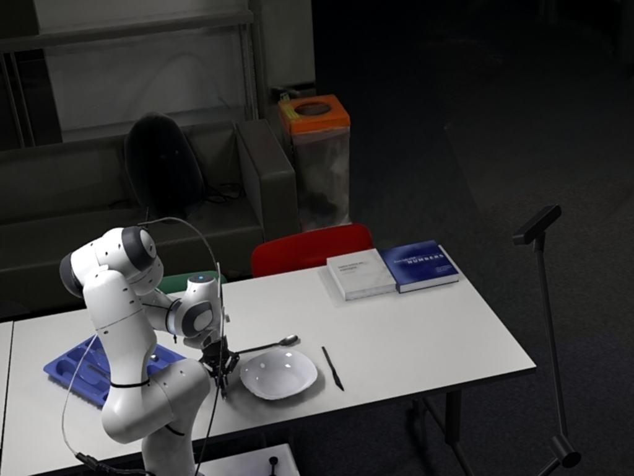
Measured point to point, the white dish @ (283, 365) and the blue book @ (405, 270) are 0.6m apart.
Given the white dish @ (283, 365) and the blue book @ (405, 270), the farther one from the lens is the blue book.
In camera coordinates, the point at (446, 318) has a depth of 2.7m.
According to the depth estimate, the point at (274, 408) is 2.4m from the camera.
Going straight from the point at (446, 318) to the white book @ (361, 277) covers 0.3m.
